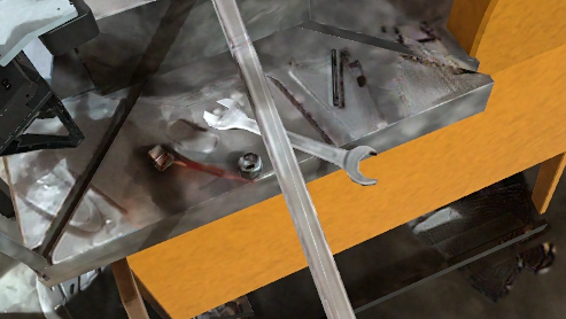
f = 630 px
Please tell me the depth of pixel (541, 102) as seen from the camera. Use mm. Just the number.
811
Please tell me the depth of the open-end wrench at (320, 148) as seen from the camera. Use mm. Just the number.
603
Please tell me the depth of pixel (446, 185) as seen from the camera. Use mm. Just the number.
906
Please tell me the depth of pixel (439, 275) as seen from the camera. Use mm. Just the number.
1295
Please tell me the depth of pixel (559, 77) as seen from the camera. Use mm. Just the number.
773
Please tell me the depth of pixel (498, 241) as seen from the camera. Use mm. Just the number.
1297
Identify the one closer to the camera: pixel (346, 241) or pixel (14, 55).
pixel (14, 55)
